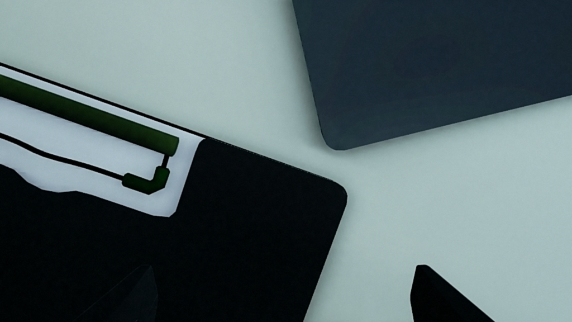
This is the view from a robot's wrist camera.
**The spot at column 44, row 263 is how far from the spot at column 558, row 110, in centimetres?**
21.9

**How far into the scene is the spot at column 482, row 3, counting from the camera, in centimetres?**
16.6

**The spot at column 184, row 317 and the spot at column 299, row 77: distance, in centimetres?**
10.9

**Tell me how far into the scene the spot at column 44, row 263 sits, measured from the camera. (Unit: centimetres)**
17.1

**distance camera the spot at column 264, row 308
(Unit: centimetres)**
17.5

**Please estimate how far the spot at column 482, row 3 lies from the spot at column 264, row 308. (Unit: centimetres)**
14.9

